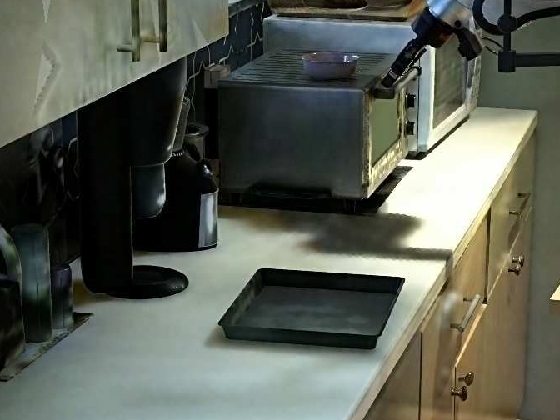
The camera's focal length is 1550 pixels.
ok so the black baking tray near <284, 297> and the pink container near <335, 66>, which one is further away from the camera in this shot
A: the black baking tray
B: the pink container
B
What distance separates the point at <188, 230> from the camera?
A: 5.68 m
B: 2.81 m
B
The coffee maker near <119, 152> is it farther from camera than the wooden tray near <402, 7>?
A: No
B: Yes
A
